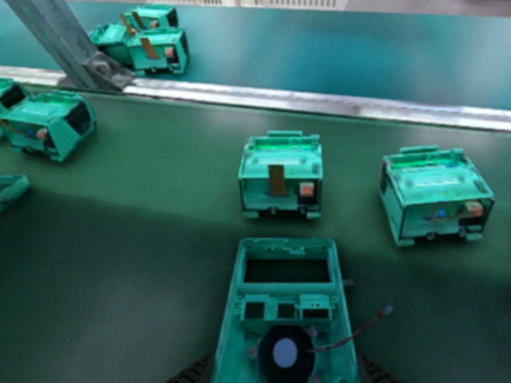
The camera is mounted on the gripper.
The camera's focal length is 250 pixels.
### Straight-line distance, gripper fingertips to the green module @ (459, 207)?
171 millimetres

